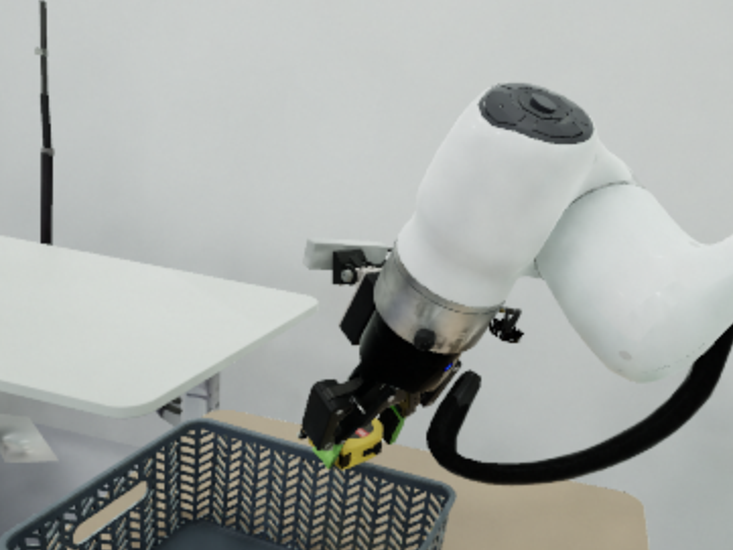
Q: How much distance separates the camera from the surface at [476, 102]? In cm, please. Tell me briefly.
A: Roughly 40 cm.
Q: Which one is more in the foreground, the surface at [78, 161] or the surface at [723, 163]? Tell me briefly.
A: Should be the surface at [723, 163].
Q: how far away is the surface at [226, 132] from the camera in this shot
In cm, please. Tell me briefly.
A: 210 cm from the camera.
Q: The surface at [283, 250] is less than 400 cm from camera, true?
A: yes
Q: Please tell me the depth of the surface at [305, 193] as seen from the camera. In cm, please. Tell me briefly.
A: Approximately 207 cm.
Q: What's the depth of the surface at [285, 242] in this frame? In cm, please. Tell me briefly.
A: I'd estimate 213 cm.
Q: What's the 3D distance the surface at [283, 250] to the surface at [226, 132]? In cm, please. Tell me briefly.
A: Best guess: 38 cm.
